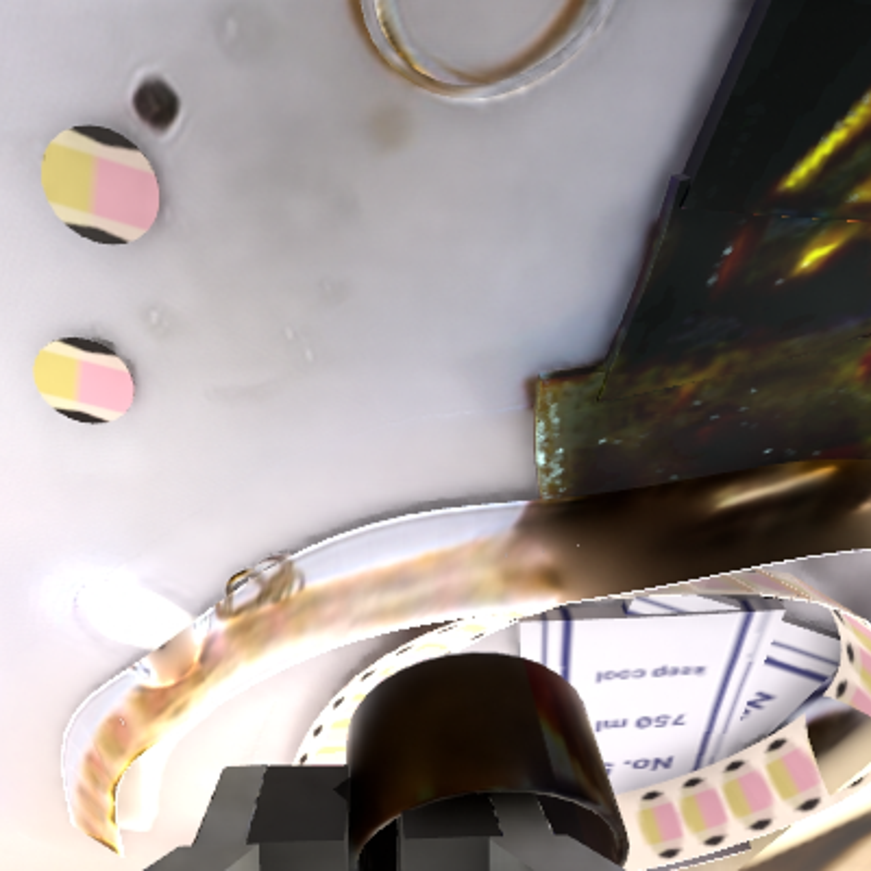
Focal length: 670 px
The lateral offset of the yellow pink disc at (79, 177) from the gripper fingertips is 56 millimetres left.
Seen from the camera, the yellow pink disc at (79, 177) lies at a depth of 130 millimetres.
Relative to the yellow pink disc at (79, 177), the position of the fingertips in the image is lower.
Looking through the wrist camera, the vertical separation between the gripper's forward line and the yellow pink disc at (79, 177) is 95 millimetres up.
